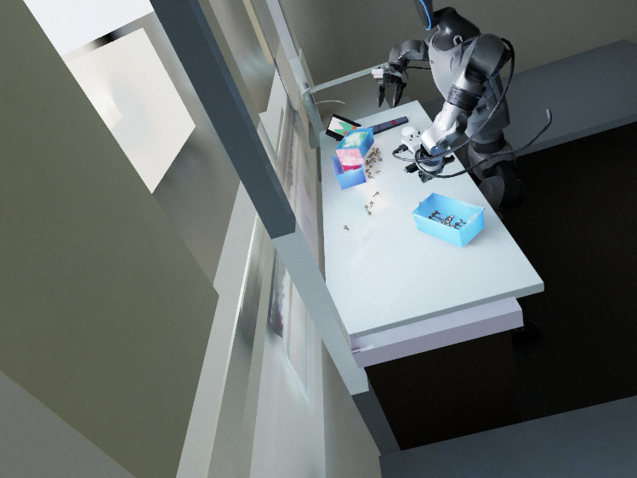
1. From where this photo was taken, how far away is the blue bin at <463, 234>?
The camera sees the blue bin at <463, 234> at a depth of 3.0 feet.
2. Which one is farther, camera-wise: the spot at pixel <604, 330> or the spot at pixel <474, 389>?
Of the spot at pixel <604, 330> and the spot at pixel <474, 389>, the one with the larger depth is the spot at pixel <604, 330>.
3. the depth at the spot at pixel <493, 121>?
The camera is separated from the spot at pixel <493, 121> by 3.6 feet.
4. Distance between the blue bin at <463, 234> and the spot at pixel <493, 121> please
The vector from the blue bin at <463, 234> to the spot at pixel <493, 121> has a length of 1.3 feet.
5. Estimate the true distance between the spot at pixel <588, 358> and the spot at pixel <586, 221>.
The spot at pixel <588, 358> and the spot at pixel <586, 221> sit about 2.4 feet from each other.
